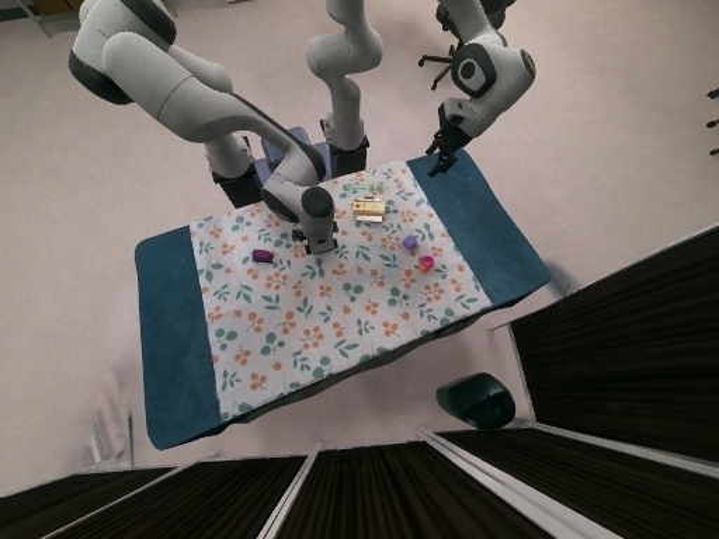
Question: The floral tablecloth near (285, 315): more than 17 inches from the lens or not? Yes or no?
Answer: yes

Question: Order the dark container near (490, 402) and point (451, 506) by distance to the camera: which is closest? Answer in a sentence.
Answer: The nearer to the camera, of the dark container near (490, 402) and point (451, 506), is point (451, 506).

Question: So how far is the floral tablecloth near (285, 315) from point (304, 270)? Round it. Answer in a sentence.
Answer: The distance separating the floral tablecloth near (285, 315) and point (304, 270) is roughly 7 inches.

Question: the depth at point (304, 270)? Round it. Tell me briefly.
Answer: Along the camera's viewing axis, point (304, 270) is 38 inches out.

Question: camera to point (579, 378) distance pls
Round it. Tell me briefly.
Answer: The distance from the camera to point (579, 378) is 39 inches.

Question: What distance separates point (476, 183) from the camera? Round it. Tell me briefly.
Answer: Judging by eye, point (476, 183) is 45 inches from the camera.

